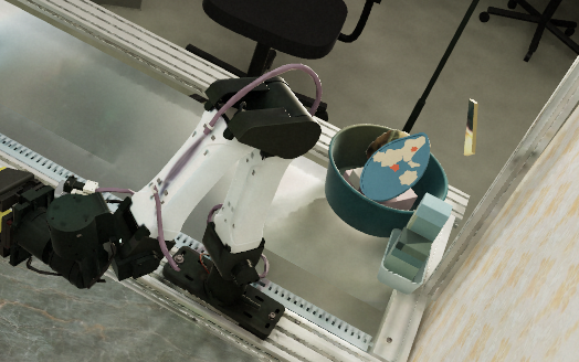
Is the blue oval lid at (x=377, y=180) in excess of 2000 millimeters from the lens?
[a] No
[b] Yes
a
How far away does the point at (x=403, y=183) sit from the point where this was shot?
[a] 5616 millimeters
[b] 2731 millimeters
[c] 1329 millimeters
c
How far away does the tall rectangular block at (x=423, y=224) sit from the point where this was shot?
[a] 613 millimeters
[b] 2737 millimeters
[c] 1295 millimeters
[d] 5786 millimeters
c
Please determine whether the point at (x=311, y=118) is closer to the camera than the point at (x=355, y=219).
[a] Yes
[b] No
a
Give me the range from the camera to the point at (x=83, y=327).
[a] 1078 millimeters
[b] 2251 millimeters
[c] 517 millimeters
a
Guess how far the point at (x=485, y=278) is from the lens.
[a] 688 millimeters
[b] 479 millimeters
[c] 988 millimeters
c
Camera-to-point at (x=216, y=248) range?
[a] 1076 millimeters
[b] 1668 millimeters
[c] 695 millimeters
a
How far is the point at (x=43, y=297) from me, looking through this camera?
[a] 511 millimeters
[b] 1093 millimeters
b
